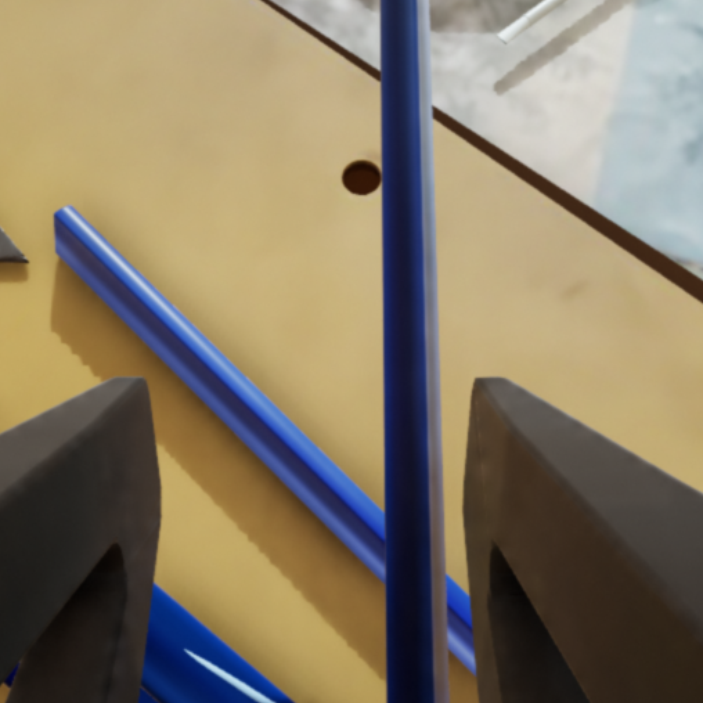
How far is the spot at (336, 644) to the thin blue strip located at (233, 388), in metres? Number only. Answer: 0.049
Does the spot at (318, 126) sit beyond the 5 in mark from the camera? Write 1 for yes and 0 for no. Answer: 1
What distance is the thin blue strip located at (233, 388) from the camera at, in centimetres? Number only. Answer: 17.2
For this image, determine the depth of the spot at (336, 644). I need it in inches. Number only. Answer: 6.6
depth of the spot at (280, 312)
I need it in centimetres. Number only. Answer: 19.1
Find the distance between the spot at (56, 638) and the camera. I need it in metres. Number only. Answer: 0.070
